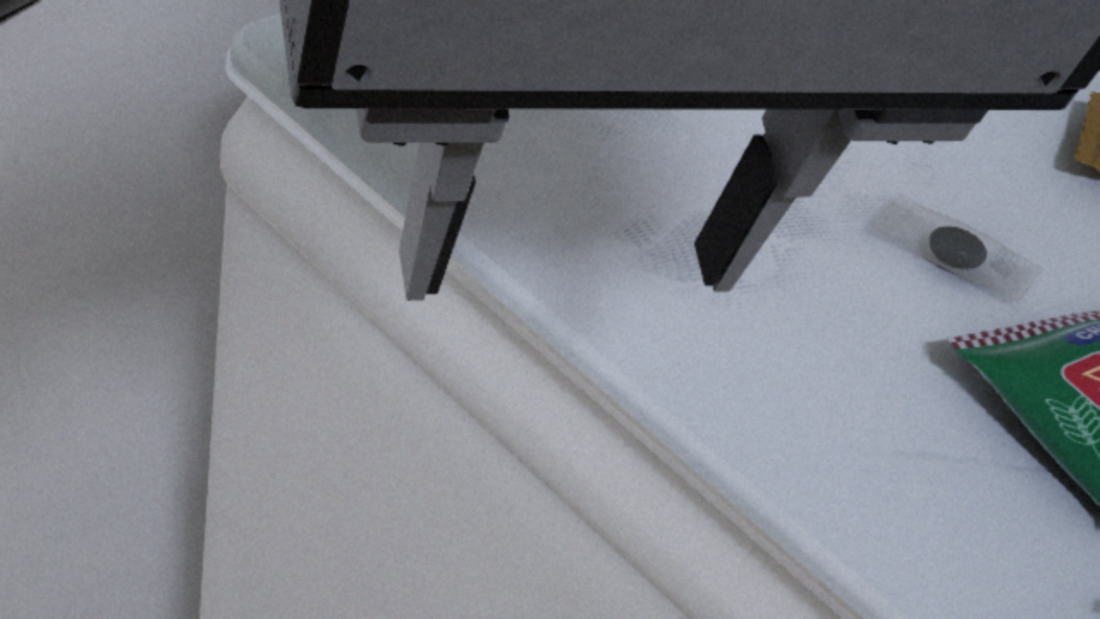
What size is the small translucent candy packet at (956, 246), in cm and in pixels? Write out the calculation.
Real size ≈ 5.7 cm
Endpoints: (883, 210), (1032, 284)
Apparent size = √((1032 − 883)² + (284 − 210)²) = 166 px
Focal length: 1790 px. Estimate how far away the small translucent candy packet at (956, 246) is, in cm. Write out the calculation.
Distance from the camera = focal length × real size / apparent size = 1790 × 5.7 / 166 = 61.5 cm
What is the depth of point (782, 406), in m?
0.55
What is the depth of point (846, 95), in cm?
33.4
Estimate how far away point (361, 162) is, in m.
0.61
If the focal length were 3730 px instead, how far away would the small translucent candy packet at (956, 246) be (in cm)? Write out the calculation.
Distance from the camera = focal length × real size / apparent size = 3730 × 5.7 / 166 = 128.1 cm
